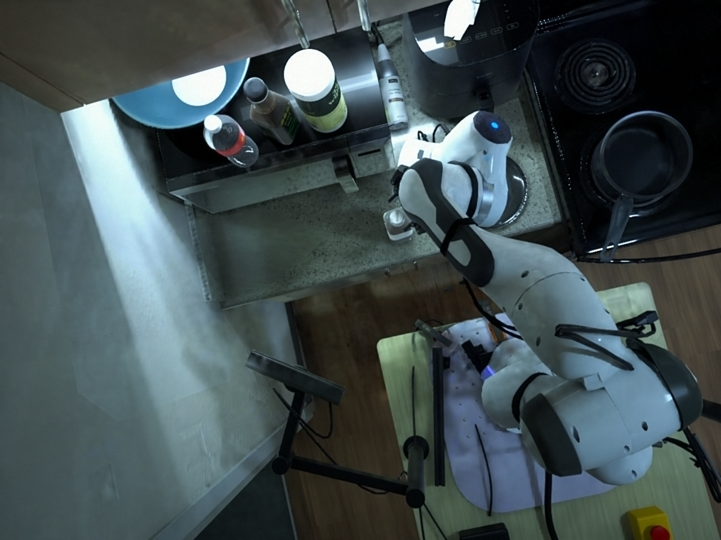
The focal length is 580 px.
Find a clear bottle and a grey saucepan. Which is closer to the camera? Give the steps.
Clear bottle: at (243, 148), depth ~ 109.3 cm
Grey saucepan: at (635, 169), depth ~ 132.6 cm
Compare the depths: 109.3 < 132.6
Closer: clear bottle
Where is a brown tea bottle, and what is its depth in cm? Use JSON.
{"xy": [276, 107], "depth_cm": 104.4}
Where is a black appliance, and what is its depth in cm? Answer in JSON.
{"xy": [446, 109], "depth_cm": 136.8}
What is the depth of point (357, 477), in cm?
108.9
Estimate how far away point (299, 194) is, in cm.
146.7
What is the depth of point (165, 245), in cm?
121.5
